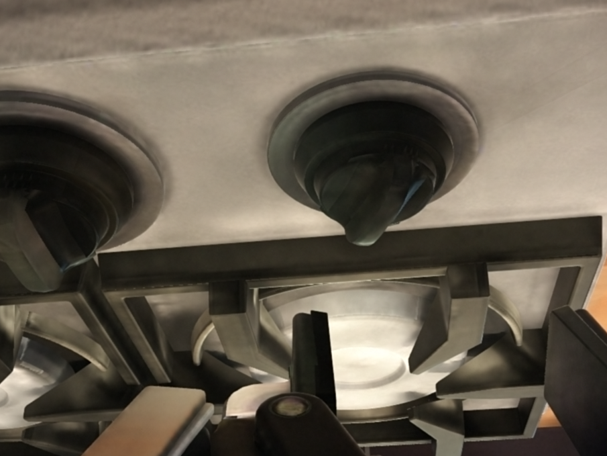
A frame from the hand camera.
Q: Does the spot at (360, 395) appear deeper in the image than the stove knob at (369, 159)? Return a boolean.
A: true
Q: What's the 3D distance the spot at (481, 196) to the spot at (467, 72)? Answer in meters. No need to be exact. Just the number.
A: 0.04
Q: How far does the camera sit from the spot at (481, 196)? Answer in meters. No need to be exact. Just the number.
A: 0.20
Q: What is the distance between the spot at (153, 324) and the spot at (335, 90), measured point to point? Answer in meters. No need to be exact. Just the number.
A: 0.11
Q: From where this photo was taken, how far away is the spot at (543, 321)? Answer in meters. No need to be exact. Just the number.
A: 0.26
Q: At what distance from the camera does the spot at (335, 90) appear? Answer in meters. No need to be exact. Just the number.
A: 0.17
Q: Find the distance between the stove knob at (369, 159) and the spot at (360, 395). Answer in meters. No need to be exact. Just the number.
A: 0.14
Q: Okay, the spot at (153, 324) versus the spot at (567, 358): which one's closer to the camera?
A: spot at (567, 358)
